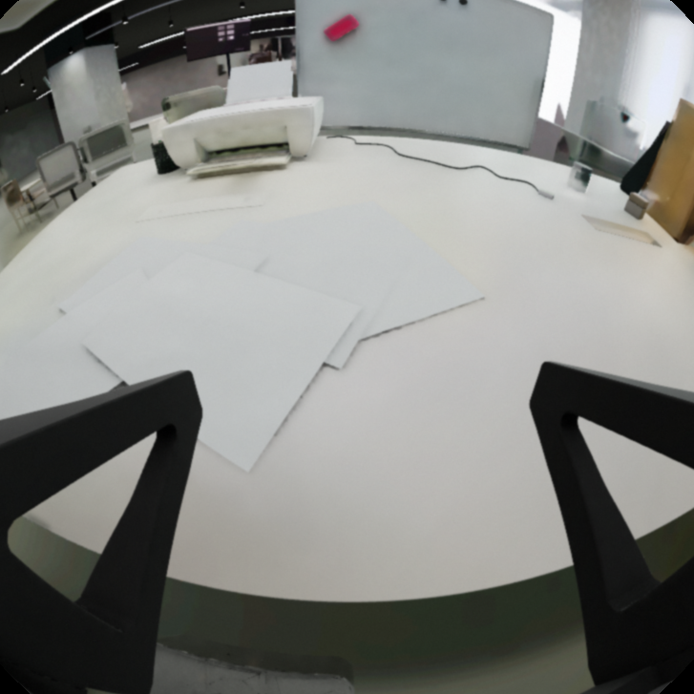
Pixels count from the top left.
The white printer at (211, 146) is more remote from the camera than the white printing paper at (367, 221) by 9.3 inches.
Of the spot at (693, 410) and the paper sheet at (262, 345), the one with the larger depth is the paper sheet at (262, 345).
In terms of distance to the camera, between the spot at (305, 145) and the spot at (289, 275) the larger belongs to the spot at (305, 145).
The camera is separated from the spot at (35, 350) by 12.4 inches.
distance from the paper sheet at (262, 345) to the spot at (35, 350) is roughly 14.3 inches
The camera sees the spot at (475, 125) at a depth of 37.5 inches.
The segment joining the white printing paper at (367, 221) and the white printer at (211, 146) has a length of 23.3 inches.
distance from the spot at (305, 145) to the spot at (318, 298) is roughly 22.8 inches
